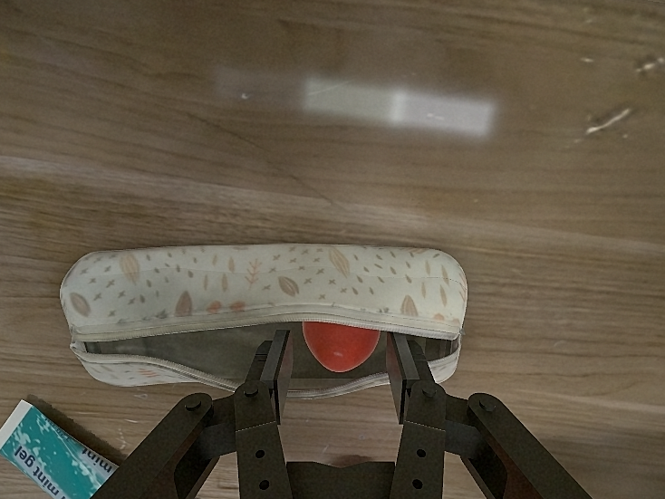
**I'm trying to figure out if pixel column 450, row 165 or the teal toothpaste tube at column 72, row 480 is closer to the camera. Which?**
Pixel column 450, row 165.

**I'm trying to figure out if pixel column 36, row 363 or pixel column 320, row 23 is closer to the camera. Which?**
Pixel column 320, row 23.

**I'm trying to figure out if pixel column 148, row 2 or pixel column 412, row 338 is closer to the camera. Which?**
Pixel column 148, row 2.

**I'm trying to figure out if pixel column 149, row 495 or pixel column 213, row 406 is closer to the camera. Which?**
Pixel column 149, row 495.

